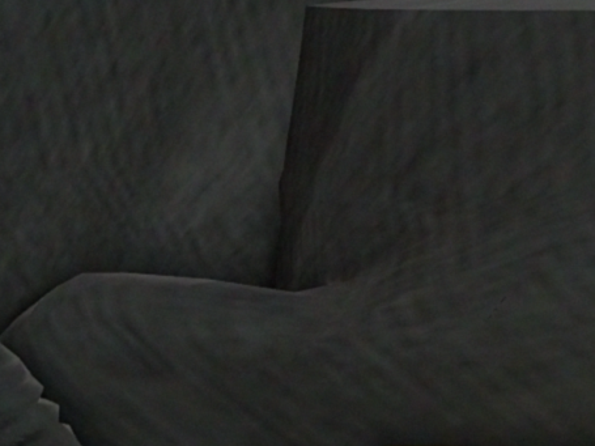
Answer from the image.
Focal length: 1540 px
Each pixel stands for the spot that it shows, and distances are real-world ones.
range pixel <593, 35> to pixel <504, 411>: 1.7 centimeters
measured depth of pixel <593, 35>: 6.8 centimeters
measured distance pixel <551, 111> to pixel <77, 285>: 2.4 centimeters
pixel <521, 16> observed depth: 7.1 centimeters
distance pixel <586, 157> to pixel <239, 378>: 1.8 centimeters
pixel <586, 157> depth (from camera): 6.5 centimeters
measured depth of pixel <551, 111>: 6.8 centimeters
